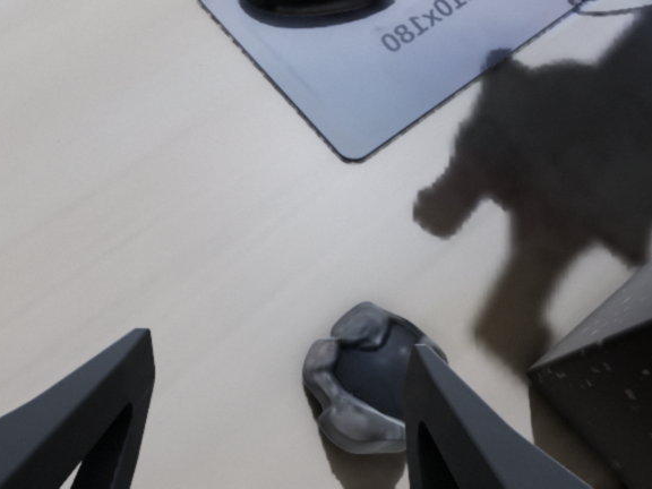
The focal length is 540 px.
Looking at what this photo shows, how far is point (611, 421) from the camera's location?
223 mm

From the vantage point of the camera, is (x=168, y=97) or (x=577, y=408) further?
(x=168, y=97)

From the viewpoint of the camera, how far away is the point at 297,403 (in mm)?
252

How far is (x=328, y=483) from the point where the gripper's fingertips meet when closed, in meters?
0.152

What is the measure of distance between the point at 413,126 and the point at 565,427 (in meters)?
0.174

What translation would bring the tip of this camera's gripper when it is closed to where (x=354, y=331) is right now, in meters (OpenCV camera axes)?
(0.023, 0.017, 0.143)

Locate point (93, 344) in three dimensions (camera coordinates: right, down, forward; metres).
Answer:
(-0.113, 0.049, 0.257)

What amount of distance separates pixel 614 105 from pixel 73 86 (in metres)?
0.320

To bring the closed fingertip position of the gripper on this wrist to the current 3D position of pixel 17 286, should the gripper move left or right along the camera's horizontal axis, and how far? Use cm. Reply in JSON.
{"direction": "left", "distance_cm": 14.7}

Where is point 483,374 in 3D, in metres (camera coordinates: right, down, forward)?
(0.075, 0.062, 0.262)

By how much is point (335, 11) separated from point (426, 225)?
0.150 meters

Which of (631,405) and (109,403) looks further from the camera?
(631,405)

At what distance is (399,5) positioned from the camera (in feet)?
1.134

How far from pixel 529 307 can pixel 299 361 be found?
0.387ft

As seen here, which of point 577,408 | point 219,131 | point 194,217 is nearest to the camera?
point 577,408

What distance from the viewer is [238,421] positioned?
24.8 cm

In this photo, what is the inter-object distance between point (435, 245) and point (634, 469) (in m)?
0.129

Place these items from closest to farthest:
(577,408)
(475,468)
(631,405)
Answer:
(475,468) → (631,405) → (577,408)

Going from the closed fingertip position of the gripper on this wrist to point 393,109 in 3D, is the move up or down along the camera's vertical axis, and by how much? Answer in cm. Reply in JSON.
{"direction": "up", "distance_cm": 10.2}

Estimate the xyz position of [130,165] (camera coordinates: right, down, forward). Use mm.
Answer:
(-109, -44, 296)

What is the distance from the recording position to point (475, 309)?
0.899ft

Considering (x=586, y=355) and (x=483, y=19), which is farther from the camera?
(x=483, y=19)

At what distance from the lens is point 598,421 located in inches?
9.12

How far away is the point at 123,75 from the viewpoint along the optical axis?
1.048ft

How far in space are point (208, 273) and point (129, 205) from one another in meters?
0.060

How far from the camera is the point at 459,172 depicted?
30.4 centimetres

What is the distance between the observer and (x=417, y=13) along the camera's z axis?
1.128 feet
